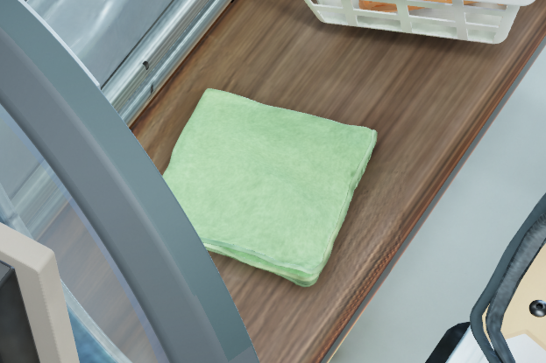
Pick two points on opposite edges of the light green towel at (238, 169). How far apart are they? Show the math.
True size ≈ 10.5 cm
Opposite edges: (175, 145), (347, 211)
Apparent size = √((347 − 175)² + (211 − 145)²) = 184 px
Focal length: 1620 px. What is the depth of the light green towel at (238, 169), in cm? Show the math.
Depth = focal length × true size ÷ apparent size = 1620 × 10.5 ÷ 184 = 92.4 cm
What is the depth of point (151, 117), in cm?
93.5
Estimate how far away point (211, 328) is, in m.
0.531
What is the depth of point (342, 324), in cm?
85.4
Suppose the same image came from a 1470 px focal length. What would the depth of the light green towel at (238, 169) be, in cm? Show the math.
Depth = focal length × true size ÷ apparent size = 1470 × 10.5 ÷ 184 = 83.9 cm
